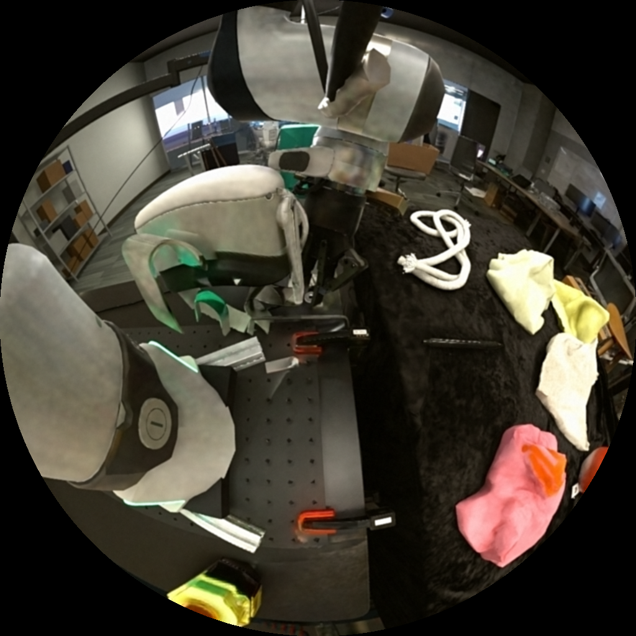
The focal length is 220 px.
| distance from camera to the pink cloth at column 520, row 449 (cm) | 12.4 |
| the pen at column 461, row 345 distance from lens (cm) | 24.1 |
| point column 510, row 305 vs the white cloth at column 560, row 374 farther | point column 510, row 305 |
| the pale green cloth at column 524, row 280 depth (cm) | 25.3 |
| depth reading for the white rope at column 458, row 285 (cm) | 28.6 |
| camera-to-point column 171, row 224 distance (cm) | 14.8 |
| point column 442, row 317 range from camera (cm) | 27.6 |
